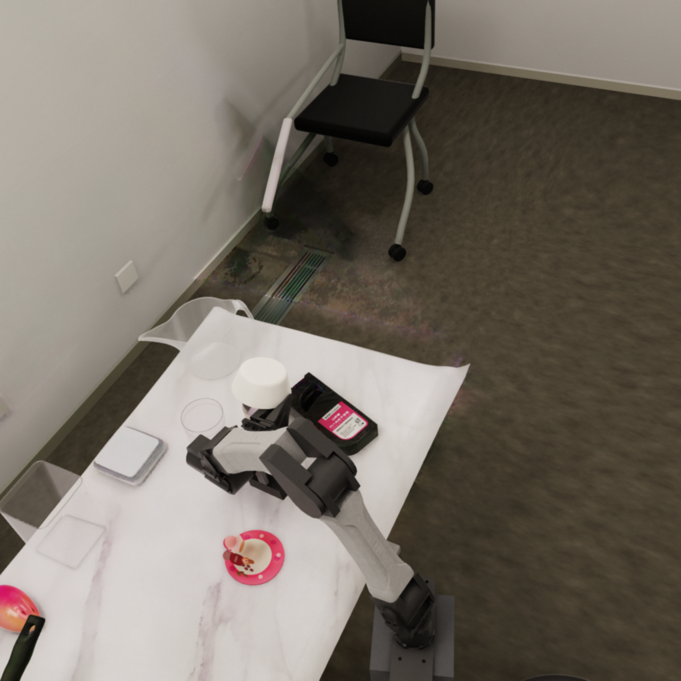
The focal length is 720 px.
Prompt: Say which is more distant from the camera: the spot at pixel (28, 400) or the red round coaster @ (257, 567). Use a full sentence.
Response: When the spot at pixel (28, 400) and the red round coaster @ (257, 567) are compared by camera distance, the farther is the spot at pixel (28, 400).

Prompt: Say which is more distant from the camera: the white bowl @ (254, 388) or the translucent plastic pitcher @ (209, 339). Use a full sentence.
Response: When the white bowl @ (254, 388) and the translucent plastic pitcher @ (209, 339) are compared by camera distance, the farther is the translucent plastic pitcher.

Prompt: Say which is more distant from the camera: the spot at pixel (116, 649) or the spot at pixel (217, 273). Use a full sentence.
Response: When the spot at pixel (116, 649) and the spot at pixel (217, 273) are compared by camera distance, the farther is the spot at pixel (217, 273).

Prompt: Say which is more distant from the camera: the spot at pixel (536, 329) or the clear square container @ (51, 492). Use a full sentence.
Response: When the spot at pixel (536, 329) and the clear square container @ (51, 492) are compared by camera distance, the farther is the spot at pixel (536, 329).

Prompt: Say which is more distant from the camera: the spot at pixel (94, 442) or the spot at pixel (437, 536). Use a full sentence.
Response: When the spot at pixel (94, 442) and the spot at pixel (437, 536) are compared by camera distance, the farther is the spot at pixel (94, 442).

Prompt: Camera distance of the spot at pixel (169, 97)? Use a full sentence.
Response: The depth of the spot at pixel (169, 97) is 2.54 metres.

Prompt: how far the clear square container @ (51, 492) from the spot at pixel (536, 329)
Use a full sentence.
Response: The distance of the clear square container @ (51, 492) from the spot at pixel (536, 329) is about 1.87 metres.

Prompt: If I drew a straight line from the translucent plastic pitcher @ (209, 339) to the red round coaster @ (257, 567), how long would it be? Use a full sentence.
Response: The red round coaster @ (257, 567) lies at a distance from the translucent plastic pitcher @ (209, 339) of about 0.62 metres.

